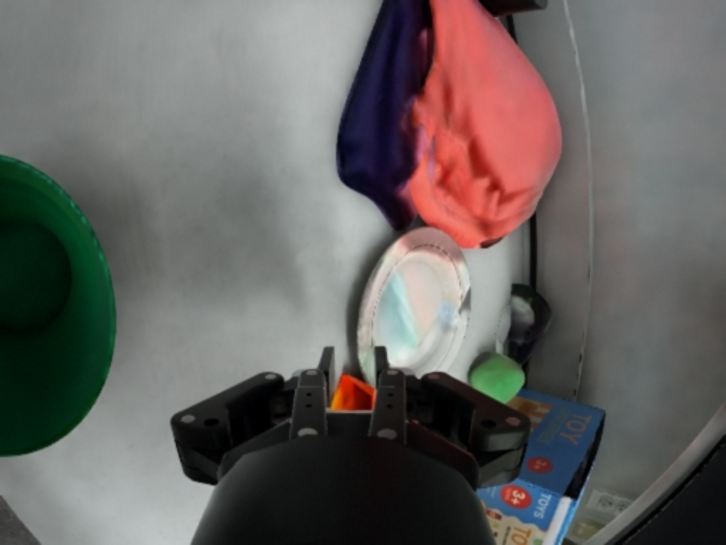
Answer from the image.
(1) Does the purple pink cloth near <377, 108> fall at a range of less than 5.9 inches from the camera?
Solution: no
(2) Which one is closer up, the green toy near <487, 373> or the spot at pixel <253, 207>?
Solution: the spot at pixel <253, 207>
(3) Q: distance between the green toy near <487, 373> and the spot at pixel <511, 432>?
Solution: 12.1 inches
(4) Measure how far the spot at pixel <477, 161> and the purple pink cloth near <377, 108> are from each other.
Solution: 4.9 inches
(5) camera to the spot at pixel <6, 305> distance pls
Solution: 4.0 inches
